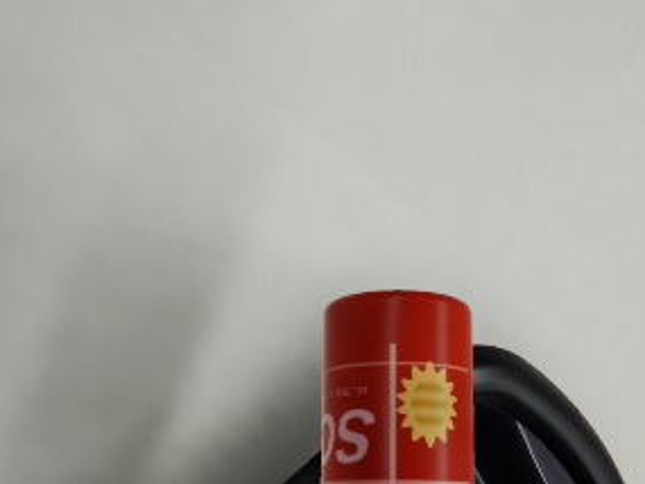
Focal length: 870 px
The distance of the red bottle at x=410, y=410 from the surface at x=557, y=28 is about 15.2 cm.
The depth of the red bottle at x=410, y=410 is 14.6 cm.
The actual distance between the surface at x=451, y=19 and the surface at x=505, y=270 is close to 7.0 cm.
